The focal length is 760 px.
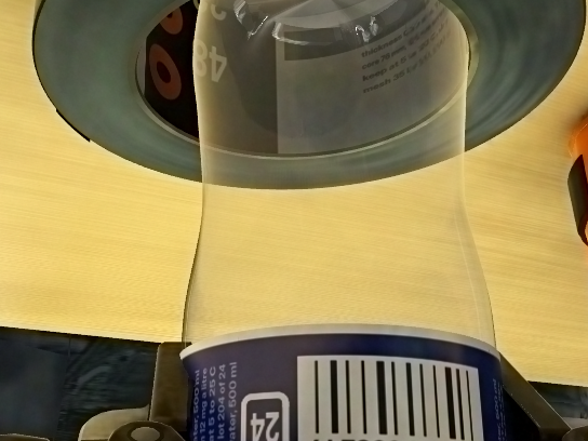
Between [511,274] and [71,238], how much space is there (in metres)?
0.272

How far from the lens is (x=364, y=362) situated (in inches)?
5.06

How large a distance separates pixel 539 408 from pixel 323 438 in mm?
44

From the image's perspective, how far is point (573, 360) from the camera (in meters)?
0.745

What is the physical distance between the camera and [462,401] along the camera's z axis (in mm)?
133

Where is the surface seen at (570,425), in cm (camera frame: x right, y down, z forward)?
(5.0, 3.8, 14.2)

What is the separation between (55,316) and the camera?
1.836ft

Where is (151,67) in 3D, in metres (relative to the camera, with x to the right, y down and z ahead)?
(-0.038, -0.040, 0.203)

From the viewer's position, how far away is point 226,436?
0.427 ft

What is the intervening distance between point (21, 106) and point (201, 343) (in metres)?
0.181

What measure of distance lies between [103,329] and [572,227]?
1.171 ft

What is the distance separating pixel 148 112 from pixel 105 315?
38.8cm

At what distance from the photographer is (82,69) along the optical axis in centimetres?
18.0

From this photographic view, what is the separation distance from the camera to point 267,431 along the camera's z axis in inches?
4.97

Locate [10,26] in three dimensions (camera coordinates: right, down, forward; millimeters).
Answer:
(-91, -62, 243)

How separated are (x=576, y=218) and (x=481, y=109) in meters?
0.129

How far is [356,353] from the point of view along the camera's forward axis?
0.423ft

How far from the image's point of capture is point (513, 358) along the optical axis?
0.731 meters
